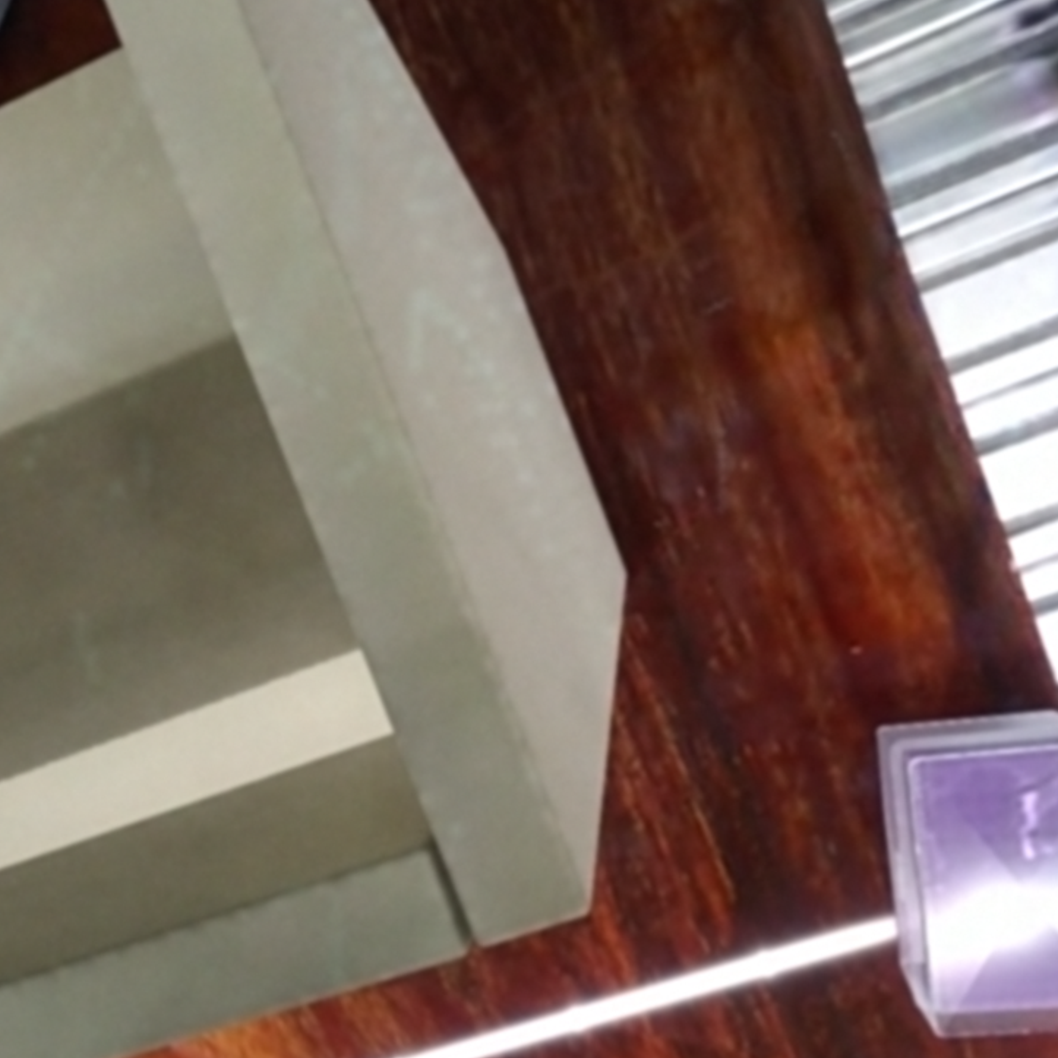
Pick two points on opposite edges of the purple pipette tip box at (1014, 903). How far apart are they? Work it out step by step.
True size ~ 13.3 cm
Opposite edges: (997, 715), (1026, 1033)
Apparent size = sqrt((1026 - 997)**2 + (1033 - 715)**2) = 319 px
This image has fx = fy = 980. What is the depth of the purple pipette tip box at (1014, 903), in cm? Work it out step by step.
Distance from the camera = focal length * true size / apparent size = 980 * 13.3 / 319 = 40.9 cm
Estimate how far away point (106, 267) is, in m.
0.215
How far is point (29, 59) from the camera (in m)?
0.486
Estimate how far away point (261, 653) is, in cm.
21.9
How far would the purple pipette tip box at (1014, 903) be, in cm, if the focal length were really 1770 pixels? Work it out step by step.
Distance from the camera = focal length * true size / apparent size = 1770 * 13.3 / 319 = 73.8 cm
